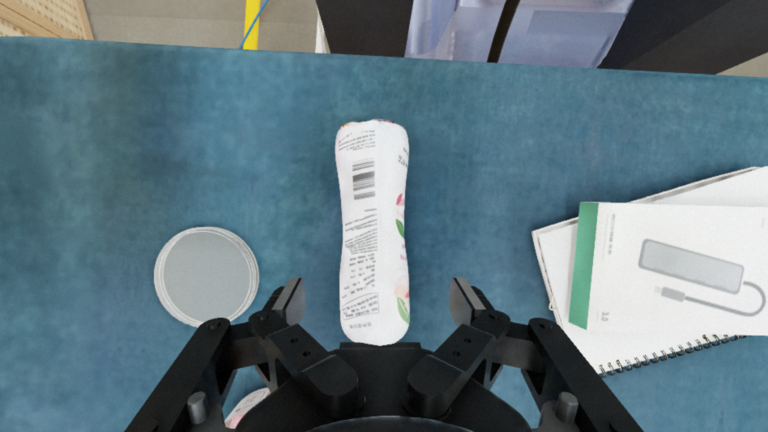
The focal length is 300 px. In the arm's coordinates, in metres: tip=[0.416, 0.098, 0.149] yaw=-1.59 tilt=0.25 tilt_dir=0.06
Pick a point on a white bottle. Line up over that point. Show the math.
White bottle: at (364, 256)
Going straight down, the gripper lands at: (377, 270)
Error right in the image ≈ -0.010 m
Error up in the image ≈ 0.011 m
Image right, in the arm's axes = (cos(yaw), sin(yaw)) = (cos(-1.59), sin(-1.59)) = (-0.019, -1.000)
Image up, in the arm's axes = (-sin(yaw), cos(yaw)) = (1.000, -0.019)
Move = error right × image right + error up × image up = -0.010 × (-0.019, -1.000) + 0.011 × (1.000, -0.019) = (0.011, 0.010) m
Goal = tip + move = (0.416, 0.098) + (0.011, 0.010) = (0.427, 0.108) m
Distance to move = √(0.011² + 0.010²) = 0.015 m
Lined up already (within 0.02 m)? 0.015 < 0.02, so yes
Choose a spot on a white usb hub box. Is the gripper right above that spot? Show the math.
White usb hub box: at (740, 283)
Going straight down, the gripper lands at: (377, 270)
Error right in the image ≈ 0.305 m
Error up in the image ≈ -0.013 m
Image right, in the arm's axes = (cos(yaw), sin(yaw)) = (cos(-1.59), sin(-1.59)) = (-0.019, -1.000)
Image up, in the arm's axes = (-sin(yaw), cos(yaw)) = (1.000, -0.019)
Move = error right × image right + error up × image up = 0.305 × (-0.019, -1.000) + (-0.013) × (1.000, -0.019) = (-0.019, -0.305) m
Goal = tip + move = (0.416, 0.098) + (-0.019, -0.305) = (0.397, -0.207) m
Distance to move = √((-0.019)² + (-0.305)²) = 0.306 m
Lined up (within 0.02 m)? 0.306 ≥ 0.02, so no
